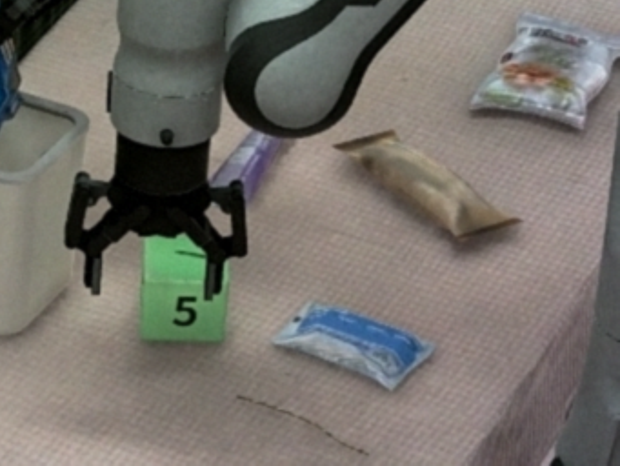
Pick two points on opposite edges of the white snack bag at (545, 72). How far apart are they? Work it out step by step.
Actual span ≈ 10.2 cm
Edge pixels: (500, 59), (599, 89)
Span in pixels = √((599 − 500)² + (89 − 59)²) = 103 px
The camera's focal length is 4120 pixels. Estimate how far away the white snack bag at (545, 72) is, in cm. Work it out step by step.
Depth = focal length × actual span ÷ span in pixels = 4120 × 10.2 ÷ 103 = 408.0 cm
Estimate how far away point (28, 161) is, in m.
3.65
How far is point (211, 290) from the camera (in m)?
3.34
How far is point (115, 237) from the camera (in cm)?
331.3
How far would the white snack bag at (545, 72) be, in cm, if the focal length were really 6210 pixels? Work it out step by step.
Depth = focal length × actual span ÷ span in pixels = 6210 × 10.2 ÷ 103 = 615.0 cm
